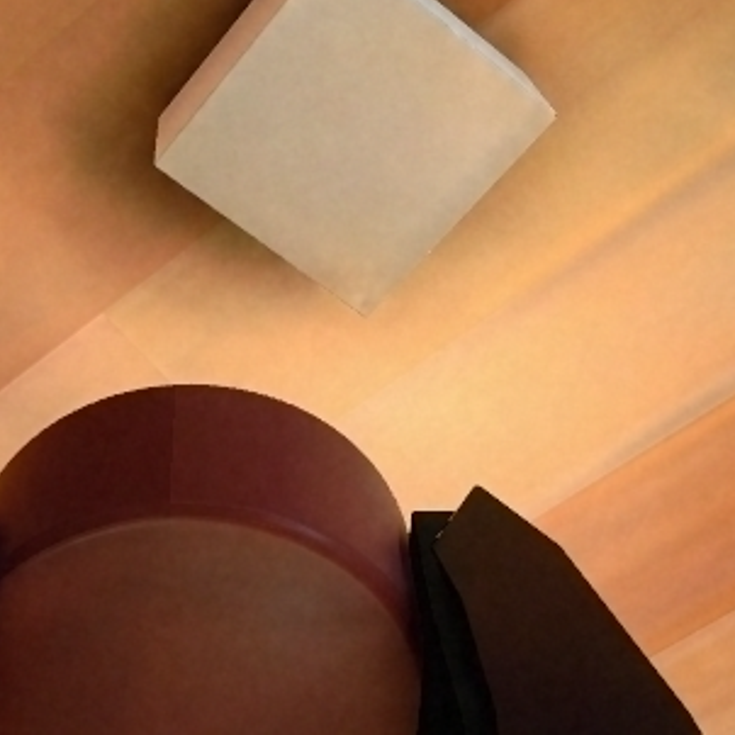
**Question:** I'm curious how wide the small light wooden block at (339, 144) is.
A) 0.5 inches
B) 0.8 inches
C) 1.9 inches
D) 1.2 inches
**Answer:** D

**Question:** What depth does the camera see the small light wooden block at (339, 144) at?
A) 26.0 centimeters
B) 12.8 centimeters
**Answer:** B

